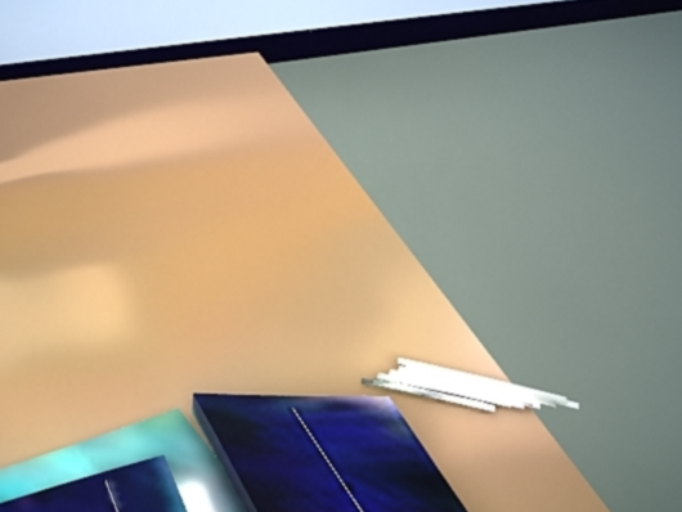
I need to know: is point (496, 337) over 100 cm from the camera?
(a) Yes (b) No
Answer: (a)
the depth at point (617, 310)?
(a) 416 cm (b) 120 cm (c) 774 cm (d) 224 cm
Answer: (d)
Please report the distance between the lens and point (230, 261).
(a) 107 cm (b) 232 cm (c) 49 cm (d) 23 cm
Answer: (a)
